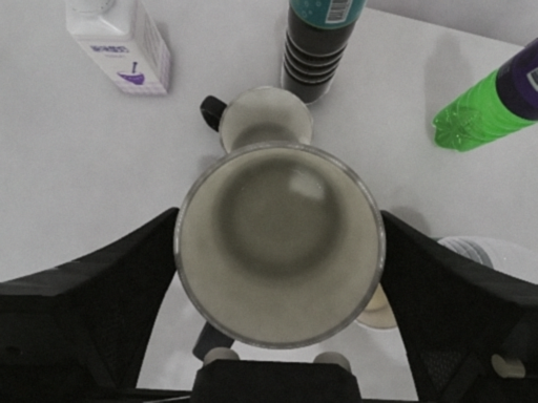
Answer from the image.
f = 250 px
Q: Need depth of the green soda bottle near (507,106) from the camera.
A: About 213 millimeters from the camera.
Q: In the wrist cam view, is the green soda bottle near (507,106) up or down from where the gripper points, and by how much?
A: Go 37 millimeters up.
Q: Work out how far left or right the green soda bottle near (507,106) is from the claw.
A: Estimate: 192 millimeters to the right.
